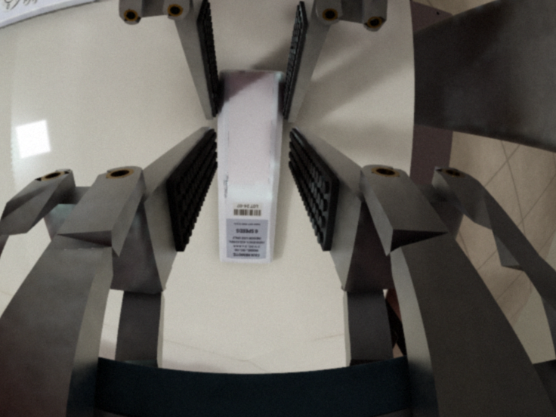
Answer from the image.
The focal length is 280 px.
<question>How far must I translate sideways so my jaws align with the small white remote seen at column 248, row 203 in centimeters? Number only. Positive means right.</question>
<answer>-0.3</answer>
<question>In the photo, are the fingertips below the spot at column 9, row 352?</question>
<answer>no</answer>
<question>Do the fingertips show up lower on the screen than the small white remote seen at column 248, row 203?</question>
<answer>no</answer>
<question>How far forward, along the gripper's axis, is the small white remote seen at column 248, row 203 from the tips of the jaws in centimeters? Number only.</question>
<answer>3.7</answer>
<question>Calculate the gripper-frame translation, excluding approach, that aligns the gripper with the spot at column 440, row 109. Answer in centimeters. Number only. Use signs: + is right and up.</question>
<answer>21.8, 1.8</answer>
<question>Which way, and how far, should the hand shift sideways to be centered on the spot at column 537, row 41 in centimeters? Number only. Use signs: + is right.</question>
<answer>22.0</answer>
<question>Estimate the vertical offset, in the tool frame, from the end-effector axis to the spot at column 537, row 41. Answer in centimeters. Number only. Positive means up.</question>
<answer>9.5</answer>
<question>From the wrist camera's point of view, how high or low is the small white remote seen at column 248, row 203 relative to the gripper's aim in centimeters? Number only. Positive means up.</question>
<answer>-4.6</answer>
